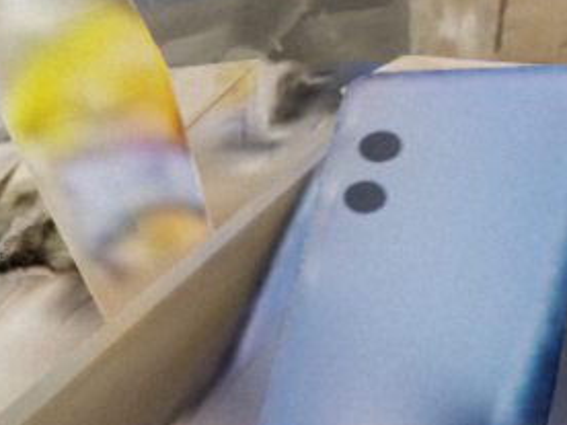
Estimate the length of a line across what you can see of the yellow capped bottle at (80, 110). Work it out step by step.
Real size ≈ 6.0 cm
Edge pixels: (14, 144), (165, 67)
Size in pixels = sqrt((165 - 14)^2 + (144 - 67)^2) = 169 px
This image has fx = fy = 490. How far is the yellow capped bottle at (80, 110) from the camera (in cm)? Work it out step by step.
Depth = focal length * real size / size in pixels = 490 * 6.0 / 169 = 17.4 cm
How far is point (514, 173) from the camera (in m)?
0.132
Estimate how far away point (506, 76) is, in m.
0.142
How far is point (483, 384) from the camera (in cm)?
11.9
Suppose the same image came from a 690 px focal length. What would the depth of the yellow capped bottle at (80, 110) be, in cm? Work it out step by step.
Depth = focal length * real size / size in pixels = 690 * 6.0 / 169 = 24.5 cm
